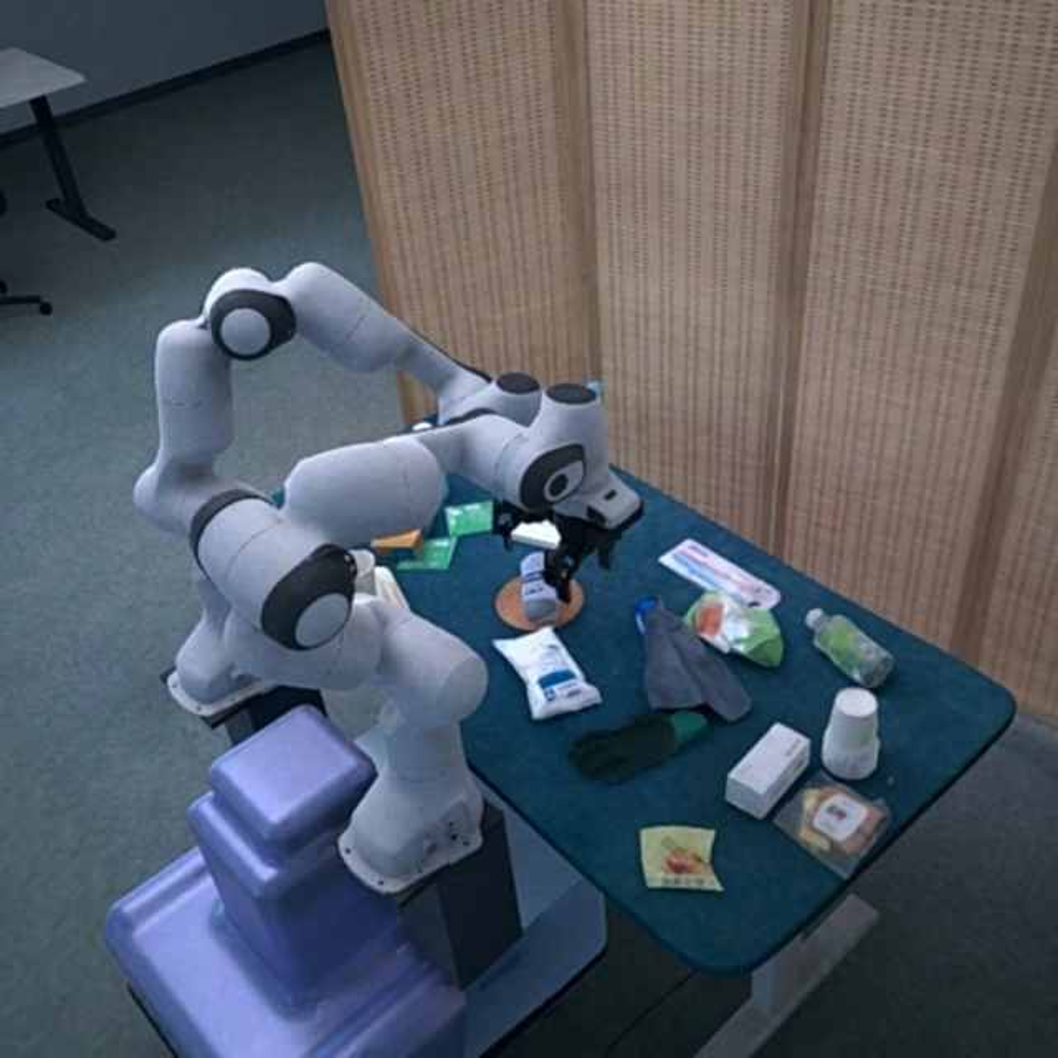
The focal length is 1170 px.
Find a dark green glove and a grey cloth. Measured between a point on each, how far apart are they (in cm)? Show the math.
Dark green glove: pixel (640, 738), depth ≈ 181.3 cm
Grey cloth: pixel (708, 680), depth ≈ 187.4 cm
Offset in the image plane ≈ 14.1 cm
Depth offset = 187.4 - 181.3 = 6.1 cm
Distance = √(offset in the image plane² + depth offset²) = √(14.1² + 6.1²) = 15.4 cm
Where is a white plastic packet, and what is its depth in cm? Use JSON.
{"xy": [554, 688], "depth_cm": 189.5}
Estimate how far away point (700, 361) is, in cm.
268.8
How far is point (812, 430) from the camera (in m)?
2.647
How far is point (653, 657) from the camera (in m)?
1.870
